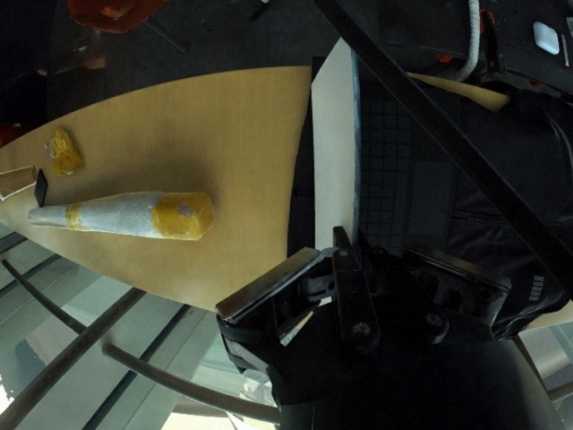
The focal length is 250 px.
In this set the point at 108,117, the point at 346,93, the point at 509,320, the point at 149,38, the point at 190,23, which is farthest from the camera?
the point at 149,38

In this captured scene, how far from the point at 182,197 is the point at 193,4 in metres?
1.24

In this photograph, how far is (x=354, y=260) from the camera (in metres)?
0.12

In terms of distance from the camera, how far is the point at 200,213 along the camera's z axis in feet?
1.11

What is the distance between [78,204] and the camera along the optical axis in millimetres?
425

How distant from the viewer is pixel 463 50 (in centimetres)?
23.1

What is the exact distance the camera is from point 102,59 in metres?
1.10

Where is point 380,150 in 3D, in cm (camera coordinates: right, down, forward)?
(12.2, -8.3, 29.8)

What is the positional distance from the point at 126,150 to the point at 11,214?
121.2 centimetres

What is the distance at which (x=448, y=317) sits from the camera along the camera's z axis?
0.243ft

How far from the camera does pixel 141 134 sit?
388 mm

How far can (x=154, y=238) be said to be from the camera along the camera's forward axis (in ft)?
1.52

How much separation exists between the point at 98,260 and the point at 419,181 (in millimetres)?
774

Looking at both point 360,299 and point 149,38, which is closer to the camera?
point 360,299

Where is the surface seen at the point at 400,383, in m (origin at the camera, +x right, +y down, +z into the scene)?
(0.021, 0.031, 0.035)

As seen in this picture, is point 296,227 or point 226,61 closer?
point 296,227

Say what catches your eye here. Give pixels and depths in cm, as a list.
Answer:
- clear cup [14, 184]: 43.9 cm
- black phone [42, 184]: 52.4 cm
- yellow wrapper [68, 159]: 43.8 cm

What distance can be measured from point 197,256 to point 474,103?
20.63 inches
